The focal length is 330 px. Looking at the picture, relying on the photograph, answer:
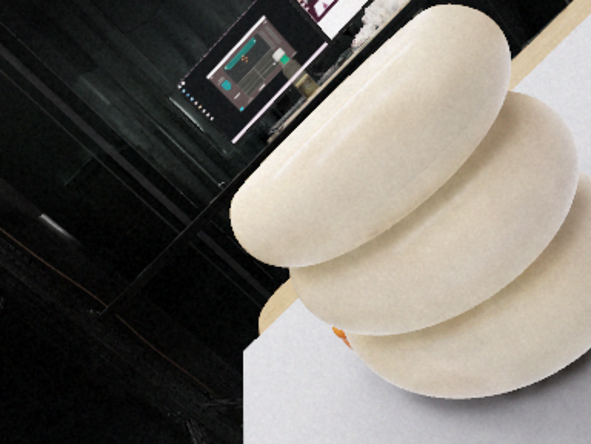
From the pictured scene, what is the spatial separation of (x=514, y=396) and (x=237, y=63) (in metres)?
1.54

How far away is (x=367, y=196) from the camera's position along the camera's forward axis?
7.3 centimetres

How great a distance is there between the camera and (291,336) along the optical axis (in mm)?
223

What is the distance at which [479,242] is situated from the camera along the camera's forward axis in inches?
3.04

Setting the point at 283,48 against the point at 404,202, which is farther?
the point at 283,48

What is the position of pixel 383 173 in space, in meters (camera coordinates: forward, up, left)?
(0.071, 0.010, -0.019)

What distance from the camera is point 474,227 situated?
3.05 inches

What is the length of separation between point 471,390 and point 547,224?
5.0cm

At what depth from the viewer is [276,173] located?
8.3 centimetres

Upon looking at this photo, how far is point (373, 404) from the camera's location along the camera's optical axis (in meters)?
0.14

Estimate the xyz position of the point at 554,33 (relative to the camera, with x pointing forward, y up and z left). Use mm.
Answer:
(335, 183, -250)

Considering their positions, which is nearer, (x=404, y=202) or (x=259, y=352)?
(x=404, y=202)

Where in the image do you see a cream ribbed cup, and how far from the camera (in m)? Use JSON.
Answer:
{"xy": [453, 228], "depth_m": 0.079}

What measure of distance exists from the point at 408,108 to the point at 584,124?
15.9 cm

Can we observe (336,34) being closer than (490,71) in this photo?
No

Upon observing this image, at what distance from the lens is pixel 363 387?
14.5 cm

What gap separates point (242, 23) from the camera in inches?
54.76

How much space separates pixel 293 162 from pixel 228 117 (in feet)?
4.82
